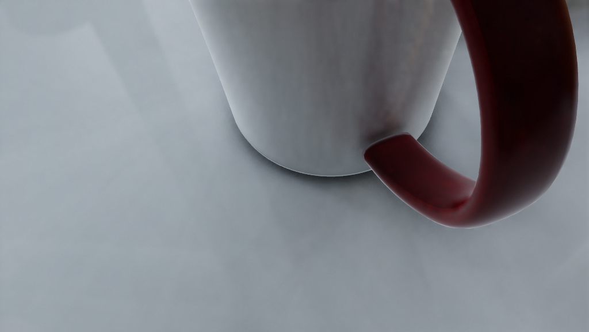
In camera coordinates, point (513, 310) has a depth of 0.14 m.
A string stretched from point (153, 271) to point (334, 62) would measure 0.08 m.
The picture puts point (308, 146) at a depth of 0.14 m.
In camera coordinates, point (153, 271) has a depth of 0.15 m.
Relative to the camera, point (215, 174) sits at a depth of 0.17 m.
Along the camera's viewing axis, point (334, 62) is 0.11 m out.
